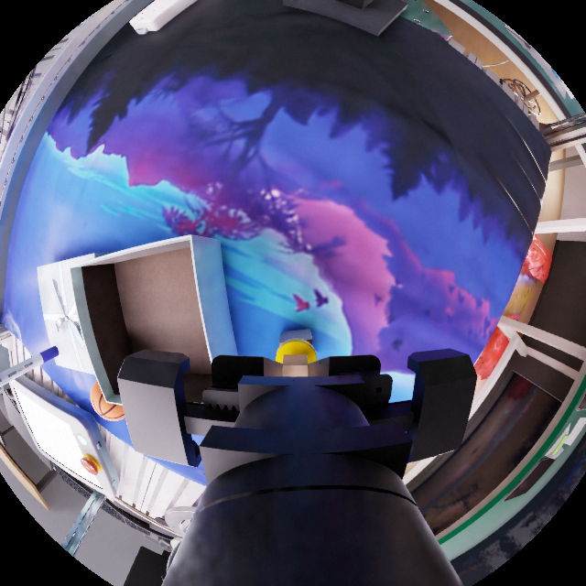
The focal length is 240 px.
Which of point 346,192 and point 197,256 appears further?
point 346,192

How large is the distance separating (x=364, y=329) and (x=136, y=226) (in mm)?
274

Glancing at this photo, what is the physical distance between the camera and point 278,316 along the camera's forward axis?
0.234m

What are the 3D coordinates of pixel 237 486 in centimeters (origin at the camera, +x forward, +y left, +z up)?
(3.4, 1.1, -3.7)

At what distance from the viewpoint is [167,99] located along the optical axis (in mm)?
191

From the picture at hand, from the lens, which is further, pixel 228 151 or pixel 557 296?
pixel 557 296

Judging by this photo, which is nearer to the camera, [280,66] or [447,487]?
[280,66]

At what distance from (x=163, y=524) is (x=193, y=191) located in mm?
736

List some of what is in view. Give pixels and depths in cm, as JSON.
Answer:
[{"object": "teach pendant tablet", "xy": [55, 417], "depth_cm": 22.8}]

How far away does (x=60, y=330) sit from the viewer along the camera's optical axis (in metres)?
0.207

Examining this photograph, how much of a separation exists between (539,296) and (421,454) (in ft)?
6.116

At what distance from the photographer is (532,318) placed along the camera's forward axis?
100.1 centimetres

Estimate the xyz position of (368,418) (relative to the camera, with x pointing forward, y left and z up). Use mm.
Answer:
(94, -35, -58)

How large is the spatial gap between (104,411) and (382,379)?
0.302 m

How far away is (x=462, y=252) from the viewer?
0.728 feet

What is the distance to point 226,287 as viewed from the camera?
0.752ft

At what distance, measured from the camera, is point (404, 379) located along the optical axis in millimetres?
246

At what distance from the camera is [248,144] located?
0.670 ft
